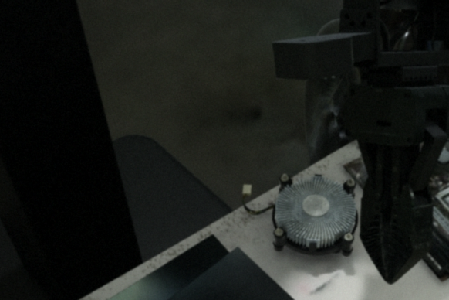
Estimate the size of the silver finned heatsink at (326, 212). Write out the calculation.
Real span ≈ 8.7 cm
Endpoints: (275, 212), (355, 212)
Span in the image = 355 - 275 = 80 px
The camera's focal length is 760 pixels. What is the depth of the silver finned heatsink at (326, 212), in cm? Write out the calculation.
Depth = focal length * real span / span in the image = 760 * 8.7 / 80 = 82.6 cm
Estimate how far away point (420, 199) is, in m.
0.650
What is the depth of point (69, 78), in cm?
92.3
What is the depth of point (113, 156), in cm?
107.3
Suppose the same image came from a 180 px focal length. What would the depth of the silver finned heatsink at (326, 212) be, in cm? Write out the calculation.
Depth = focal length * real span / span in the image = 180 * 8.7 / 80 = 19.6 cm
